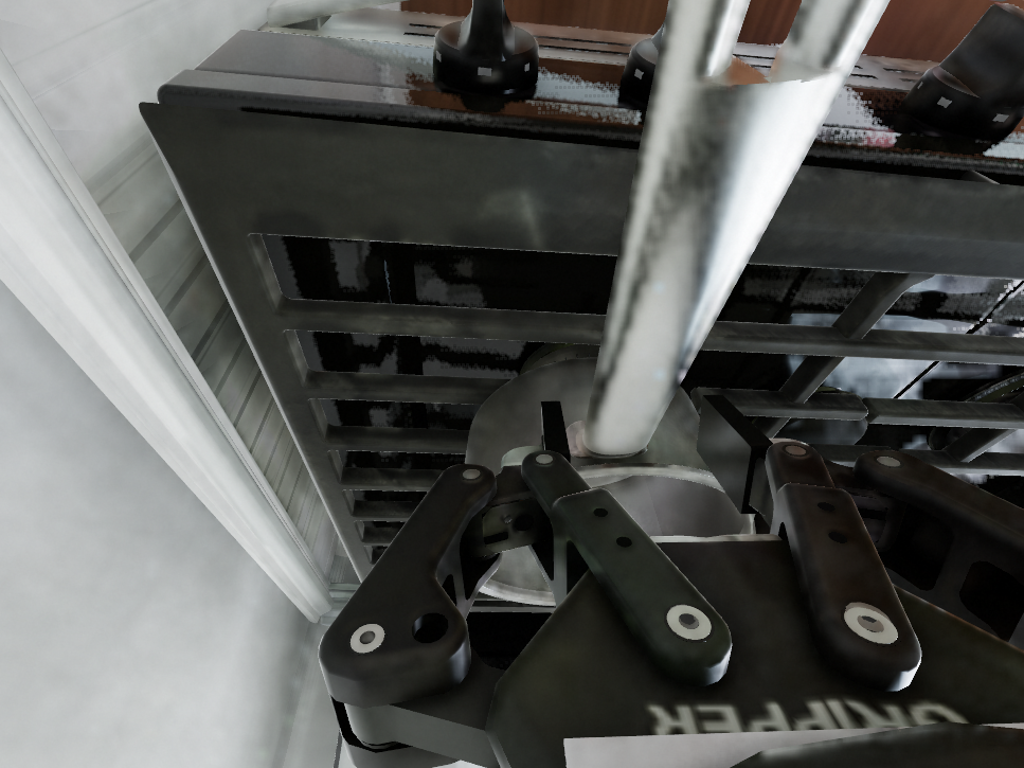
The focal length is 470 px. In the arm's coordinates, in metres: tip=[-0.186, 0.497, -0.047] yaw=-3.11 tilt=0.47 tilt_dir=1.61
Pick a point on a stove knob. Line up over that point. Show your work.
Stove knob: pixel (957, 95)
Going straight down, the gripper lands at: (625, 409)
Gap right in the image ≈ 0.179 m
Gap up in the image ≈ 0.040 m
Image right, in the arm's axes = (cos(yaw), sin(yaw)) = (cos(-3.11), sin(-3.11)) = (-1.000, -0.032)
Image up, in the arm's axes = (-sin(yaw), cos(yaw)) = (0.032, -1.000)
Move = gap right × image right + gap up × image up = 0.179 × (-1.000, -0.032) + 0.040 × (0.032, -1.000) = (-0.178, -0.046) m
New position = tip + move = (-0.186, 0.497) + (-0.178, -0.046) = (-0.364, 0.451) m
Length of the move = √((-0.178)² + (-0.046)²) = 0.184 m
Lined up to begin with (within 0.02 m)? 0.184 ≥ 0.02, so no
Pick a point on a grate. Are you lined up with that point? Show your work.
Grate: pixel (545, 211)
Going straight down, the gripper lands at: (625, 409)
Gap right in the image ≈ -0.026 m
Gap up in the image ≈ 0.045 m
Image right, in the arm's axes = (cos(yaw), sin(yaw)) = (cos(-3.11), sin(-3.11)) = (-1.000, -0.032)
Image up, in the arm's axes = (-sin(yaw), cos(yaw)) = (0.032, -1.000)
Move = gap right × image right + gap up × image up = -0.026 × (-1.000, -0.032) + 0.045 × (0.032, -1.000) = (0.027, -0.044) m
New position = tip + move = (-0.186, 0.497) + (0.027, -0.044) = (-0.159, 0.453) m
Length of the move = √(0.027² + (-0.044)²) = 0.052 m
Lined up (within 0.02 m)? 0.052 ≥ 0.02, so no
